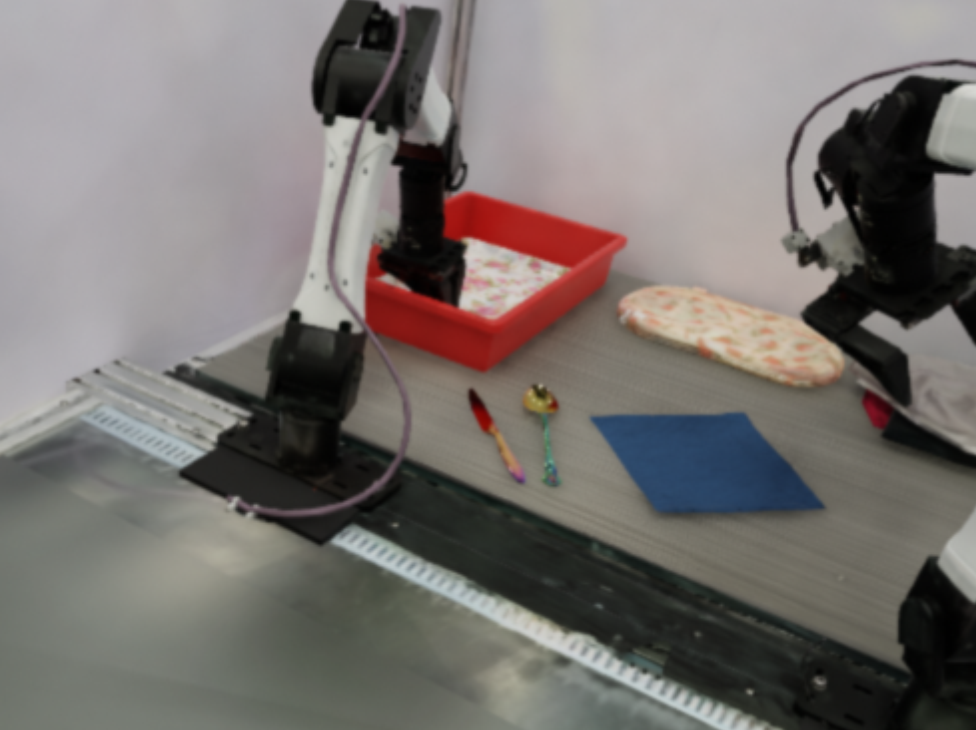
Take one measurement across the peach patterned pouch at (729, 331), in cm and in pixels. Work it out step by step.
Real span: about 31.4 cm
Edges: (624, 297), (841, 369)
Apparent span = sqrt((841 - 624)^2 + (369 - 297)^2) = 229 px
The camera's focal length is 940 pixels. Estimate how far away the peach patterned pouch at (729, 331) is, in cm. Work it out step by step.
Distance = focal length * real span / apparent span = 940 * 31.4 / 229 = 128.9 cm
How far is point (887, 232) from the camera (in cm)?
78.9
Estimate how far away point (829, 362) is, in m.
1.272
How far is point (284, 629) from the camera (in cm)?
78.8
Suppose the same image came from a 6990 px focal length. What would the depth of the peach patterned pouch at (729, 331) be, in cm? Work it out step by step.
Distance = focal length * real span / apparent span = 6990 * 31.4 / 229 = 958.5 cm
